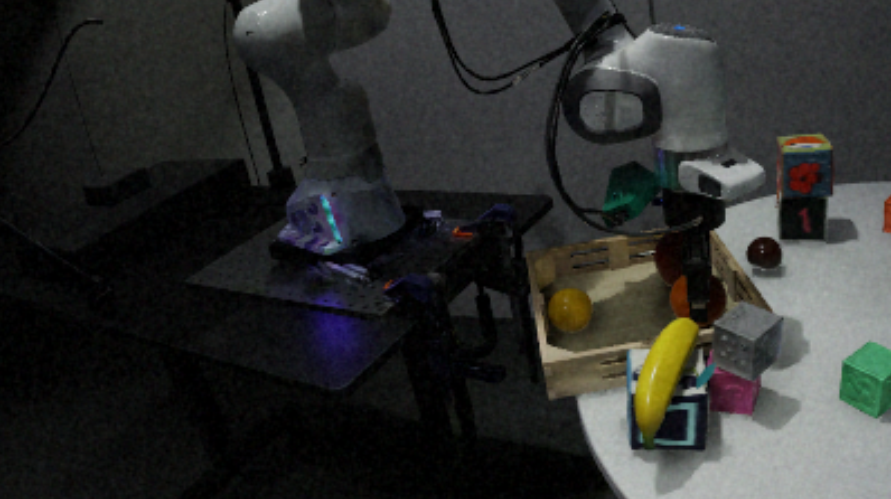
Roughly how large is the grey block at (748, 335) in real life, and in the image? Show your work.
Physical size ~ 7.5 cm
Endpoints: (734, 374), (759, 308)
Size in the image = sqrt((759 - 734)**2 + (374 - 308)**2) = 71 px
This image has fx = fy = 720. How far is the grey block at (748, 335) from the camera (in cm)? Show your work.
Distance = focal length * physical size / size in the image = 720 * 7.5 / 71 = 76.1 cm
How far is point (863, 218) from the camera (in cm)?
113.5
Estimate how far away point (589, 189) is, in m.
2.137
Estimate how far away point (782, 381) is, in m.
0.795
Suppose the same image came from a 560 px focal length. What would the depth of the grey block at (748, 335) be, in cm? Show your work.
Distance = focal length * physical size / size in the image = 560 * 7.5 / 71 = 59.2 cm
